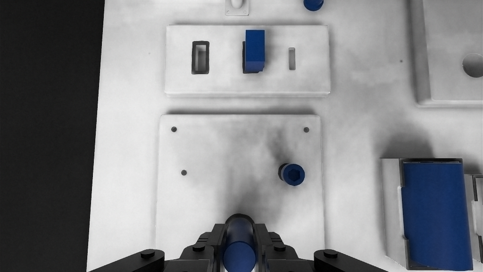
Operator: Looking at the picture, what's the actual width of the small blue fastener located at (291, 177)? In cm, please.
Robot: 1.4
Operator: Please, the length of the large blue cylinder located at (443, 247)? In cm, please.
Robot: 5.8
